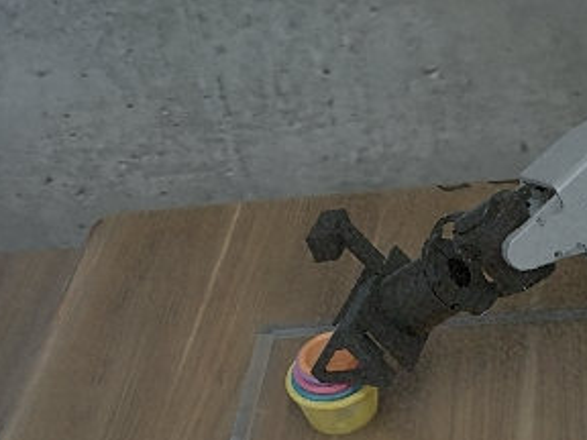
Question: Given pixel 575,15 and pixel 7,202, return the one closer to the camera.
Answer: pixel 575,15

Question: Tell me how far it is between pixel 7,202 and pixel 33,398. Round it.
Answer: approx. 0.4 m

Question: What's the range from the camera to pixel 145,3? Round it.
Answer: approx. 1.5 m

